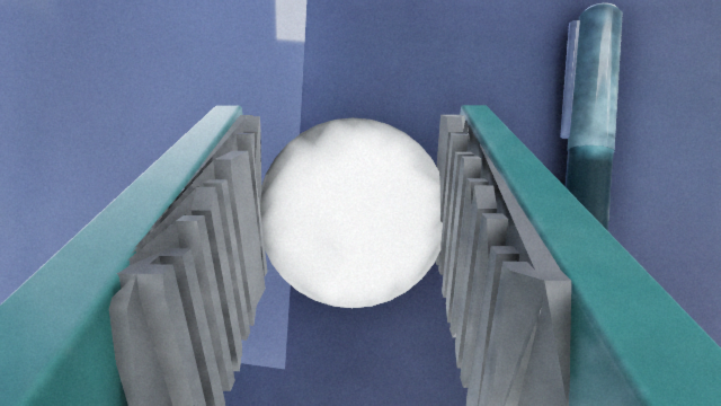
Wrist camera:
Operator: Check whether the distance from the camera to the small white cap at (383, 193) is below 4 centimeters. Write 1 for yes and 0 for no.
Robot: 0
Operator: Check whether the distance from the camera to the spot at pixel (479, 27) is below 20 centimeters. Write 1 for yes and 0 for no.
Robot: 1
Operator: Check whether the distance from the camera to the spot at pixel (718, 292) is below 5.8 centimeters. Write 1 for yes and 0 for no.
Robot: 0
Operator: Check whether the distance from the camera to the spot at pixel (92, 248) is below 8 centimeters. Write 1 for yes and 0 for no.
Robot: 1
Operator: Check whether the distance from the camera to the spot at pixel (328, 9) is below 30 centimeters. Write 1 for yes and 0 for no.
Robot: 1
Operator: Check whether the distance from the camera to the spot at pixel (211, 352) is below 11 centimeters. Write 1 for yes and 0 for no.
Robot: 1
